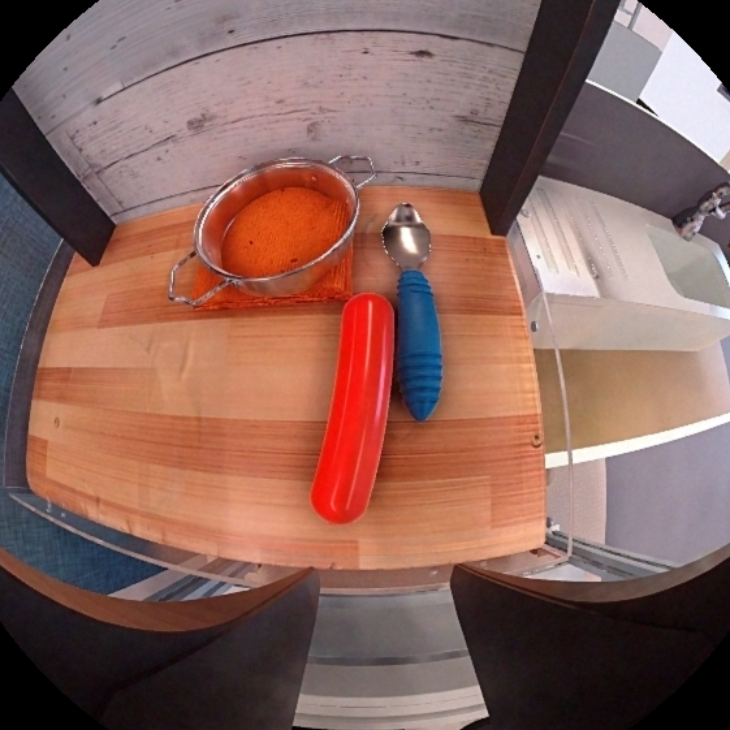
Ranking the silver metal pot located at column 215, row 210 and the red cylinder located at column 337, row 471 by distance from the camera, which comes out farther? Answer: the silver metal pot
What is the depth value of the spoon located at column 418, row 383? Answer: about 5.8 inches
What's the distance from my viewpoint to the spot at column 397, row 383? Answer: about 6.3 inches
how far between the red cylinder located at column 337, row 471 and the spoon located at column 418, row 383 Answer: about 2.2 inches
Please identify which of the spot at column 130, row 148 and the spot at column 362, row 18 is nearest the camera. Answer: the spot at column 362, row 18
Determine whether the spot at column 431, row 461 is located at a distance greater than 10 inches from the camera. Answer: no
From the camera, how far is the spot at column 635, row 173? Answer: about 6.0 inches
